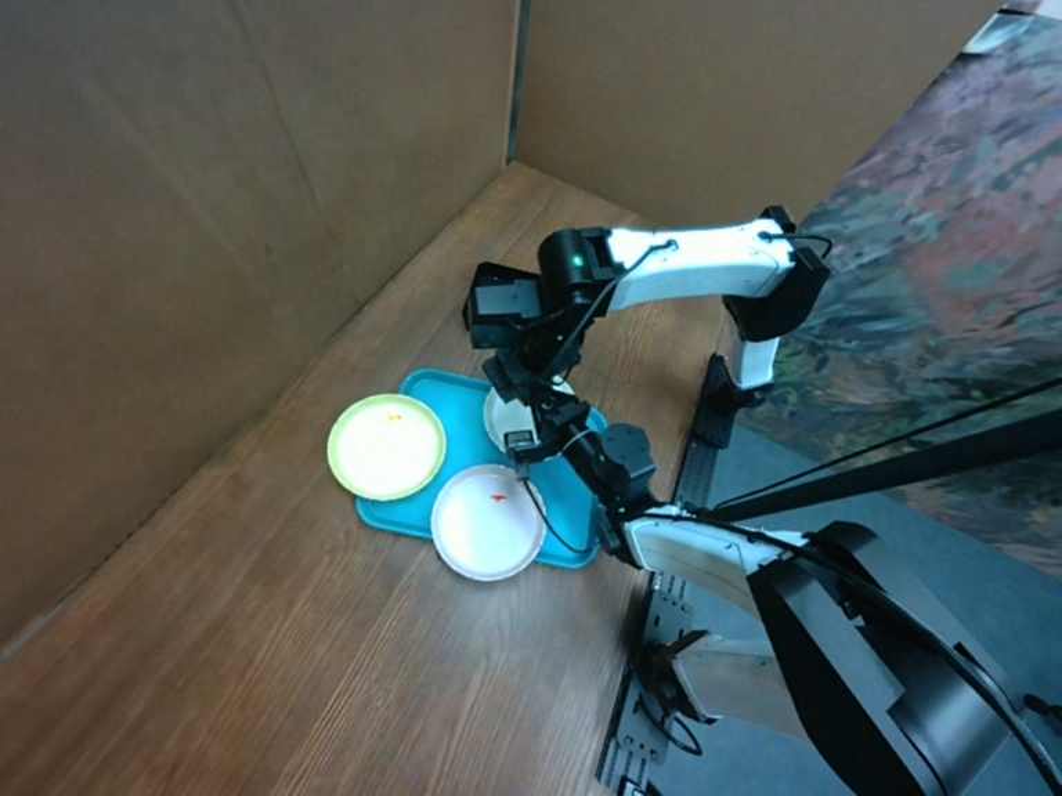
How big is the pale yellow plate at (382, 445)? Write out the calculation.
Physical size ≈ 18.5 cm
Edge pixels: (345, 487), (427, 406)
Size in pixels = √((427 − 345)² + (487 − 406)²) = 115 px
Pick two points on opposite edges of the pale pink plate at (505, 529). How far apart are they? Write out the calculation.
Physical size ≈ 18.3 cm
Edge pixels: (458, 474), (512, 574)
Size in pixels = √((512 − 458)² + (574 − 474)²) = 114 px
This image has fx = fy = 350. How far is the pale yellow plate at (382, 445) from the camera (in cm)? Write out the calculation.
Depth = focal length × physical size ÷ size in pixels = 350 × 18.5 ÷ 115 = 56.3 cm
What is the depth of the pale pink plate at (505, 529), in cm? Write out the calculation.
Depth = focal length × physical size ÷ size in pixels = 350 × 18.3 ÷ 114 = 56.2 cm
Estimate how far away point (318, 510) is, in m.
0.566
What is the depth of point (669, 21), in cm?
72.6
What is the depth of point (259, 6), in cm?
36.9
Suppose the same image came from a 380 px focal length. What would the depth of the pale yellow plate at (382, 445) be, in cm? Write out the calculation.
Depth = focal length × physical size ÷ size in pixels = 380 × 18.5 ÷ 115 = 61.1 cm
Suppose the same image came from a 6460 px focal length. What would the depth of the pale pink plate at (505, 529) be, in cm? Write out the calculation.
Depth = focal length × physical size ÷ size in pixels = 6460 × 18.3 ÷ 114 = 1037.0 cm
